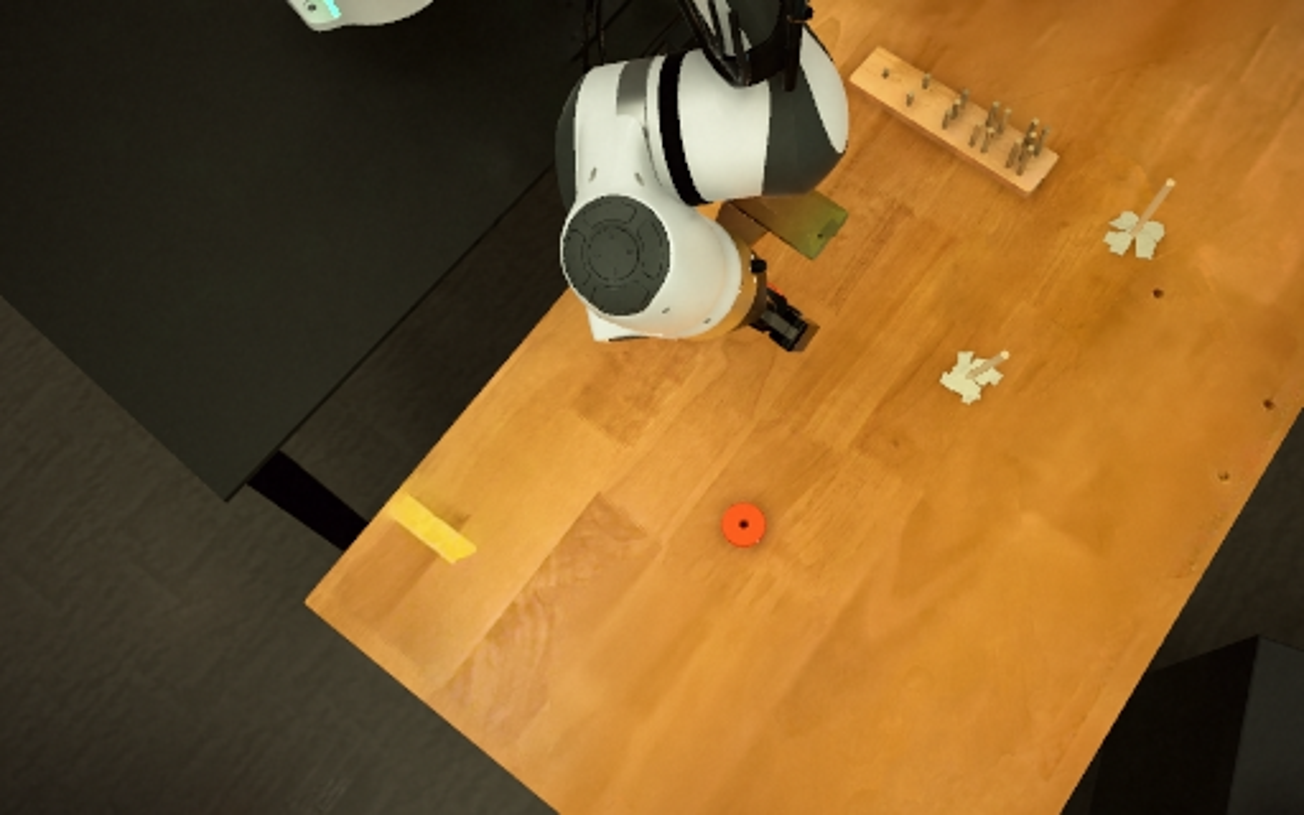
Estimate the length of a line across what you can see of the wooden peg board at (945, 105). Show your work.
Physical span ≈ 21.1 cm
Opposite edges: (868, 57), (1049, 170)
Span in pixels = √((1049 − 868)² + (170 − 57)²) = 213 px
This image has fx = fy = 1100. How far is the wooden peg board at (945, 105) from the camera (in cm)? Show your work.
Distance from the camera = focal length × physical span ÷ span in pixels = 1100 × 21.1 ÷ 213 = 109.0 cm
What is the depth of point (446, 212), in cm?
108.1
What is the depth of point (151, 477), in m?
1.732
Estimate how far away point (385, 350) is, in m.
1.784
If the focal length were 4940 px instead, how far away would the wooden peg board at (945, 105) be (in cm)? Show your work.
Distance from the camera = focal length × physical span ÷ span in pixels = 4940 × 21.1 ÷ 213 = 489.4 cm
